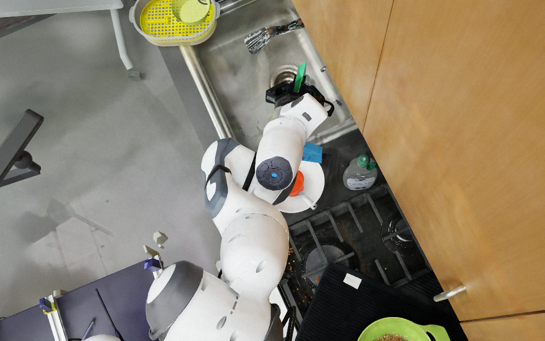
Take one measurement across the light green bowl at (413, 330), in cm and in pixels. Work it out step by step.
Real size ≈ 18.5 cm
Edges: (364, 329), (444, 329)
Size in pixels = 444 − 364 = 80 px
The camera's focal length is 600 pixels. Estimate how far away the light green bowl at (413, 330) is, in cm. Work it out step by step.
Distance = focal length × real size ÷ size in pixels = 600 × 18.5 ÷ 80 = 138.8 cm
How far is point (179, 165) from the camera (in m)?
2.634
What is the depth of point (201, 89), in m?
1.778
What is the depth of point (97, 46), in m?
2.823
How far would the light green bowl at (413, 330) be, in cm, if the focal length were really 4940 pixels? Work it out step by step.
Distance = focal length × real size ÷ size in pixels = 4940 × 18.5 ÷ 80 = 1142.4 cm
